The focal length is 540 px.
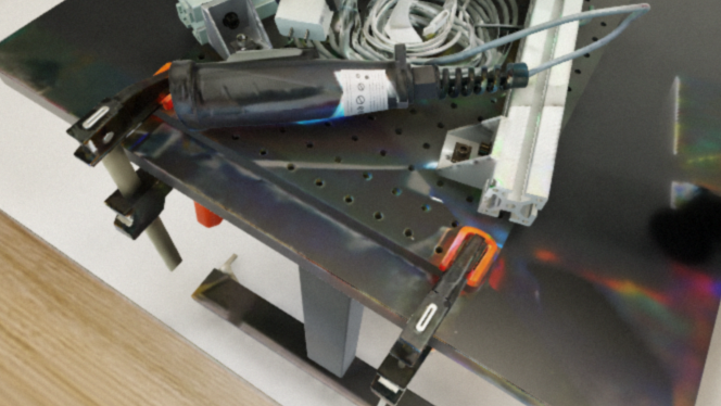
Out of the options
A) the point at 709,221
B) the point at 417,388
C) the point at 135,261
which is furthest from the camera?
the point at 135,261

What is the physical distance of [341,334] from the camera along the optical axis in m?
0.771

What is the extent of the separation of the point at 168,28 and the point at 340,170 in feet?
0.721

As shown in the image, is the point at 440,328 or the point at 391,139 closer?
the point at 440,328

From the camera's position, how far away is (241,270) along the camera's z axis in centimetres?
117.1

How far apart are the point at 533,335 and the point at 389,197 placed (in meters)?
0.139

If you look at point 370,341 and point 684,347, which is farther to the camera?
point 370,341

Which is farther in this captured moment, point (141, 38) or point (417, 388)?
point (417, 388)

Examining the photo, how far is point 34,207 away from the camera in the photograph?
121.0 cm

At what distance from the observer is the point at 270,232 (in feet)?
1.280

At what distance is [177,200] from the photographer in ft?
4.085

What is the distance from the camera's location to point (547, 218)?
414 millimetres

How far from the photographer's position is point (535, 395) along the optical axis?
1.130ft

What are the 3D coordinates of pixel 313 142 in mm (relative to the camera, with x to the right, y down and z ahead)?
(-36, -47, 418)

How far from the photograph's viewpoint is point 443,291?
0.329 m

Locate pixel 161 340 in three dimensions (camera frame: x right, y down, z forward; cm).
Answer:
(-14.2, 9.8, 38.8)

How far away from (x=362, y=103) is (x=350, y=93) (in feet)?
0.039

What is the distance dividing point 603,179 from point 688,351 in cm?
14.3

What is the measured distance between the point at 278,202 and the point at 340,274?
2.89 inches

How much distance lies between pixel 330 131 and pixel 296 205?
0.066 meters

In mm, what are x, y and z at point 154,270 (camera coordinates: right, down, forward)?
(-436, 144, 1157)

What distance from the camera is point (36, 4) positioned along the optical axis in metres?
1.518

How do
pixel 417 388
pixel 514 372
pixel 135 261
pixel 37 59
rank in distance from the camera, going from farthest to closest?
pixel 135 261, pixel 417 388, pixel 37 59, pixel 514 372
